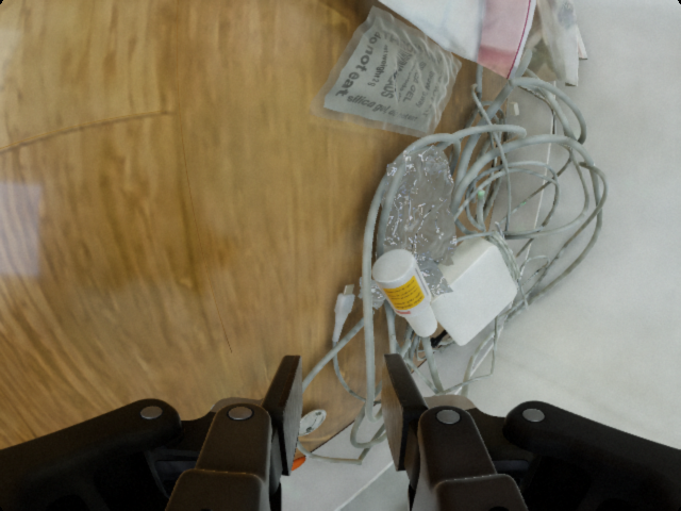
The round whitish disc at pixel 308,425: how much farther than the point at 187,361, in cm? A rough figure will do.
8 centimeters
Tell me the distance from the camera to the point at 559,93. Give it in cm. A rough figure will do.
12 centimeters
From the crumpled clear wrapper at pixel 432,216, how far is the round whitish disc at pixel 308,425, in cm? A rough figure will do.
17 centimeters
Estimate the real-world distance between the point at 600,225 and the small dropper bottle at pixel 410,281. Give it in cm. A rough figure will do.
19 centimeters
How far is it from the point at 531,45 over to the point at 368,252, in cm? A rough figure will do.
23 centimeters
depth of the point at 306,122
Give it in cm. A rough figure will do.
11 centimeters
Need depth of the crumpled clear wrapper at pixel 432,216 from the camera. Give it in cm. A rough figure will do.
17 centimeters
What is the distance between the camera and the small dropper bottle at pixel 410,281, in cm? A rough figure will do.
15 centimeters
